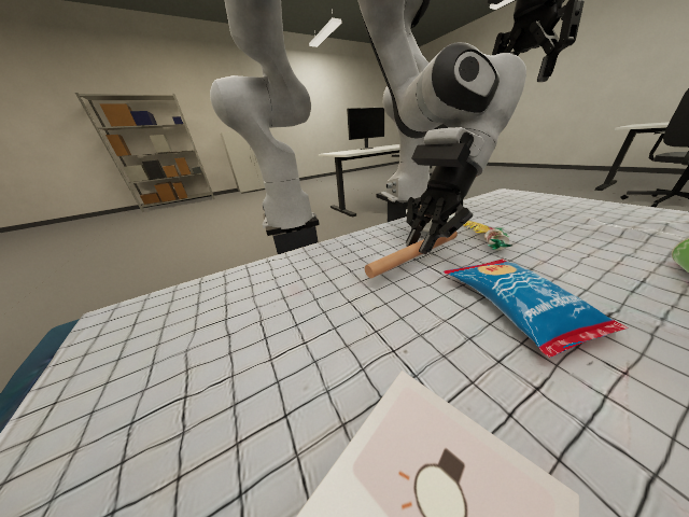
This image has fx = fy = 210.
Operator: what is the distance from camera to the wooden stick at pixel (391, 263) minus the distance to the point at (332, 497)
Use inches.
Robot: 11.1
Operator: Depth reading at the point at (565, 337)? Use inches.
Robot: 9.8
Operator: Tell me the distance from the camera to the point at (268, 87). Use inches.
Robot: 20.6
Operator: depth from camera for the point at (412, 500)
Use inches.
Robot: 3.9
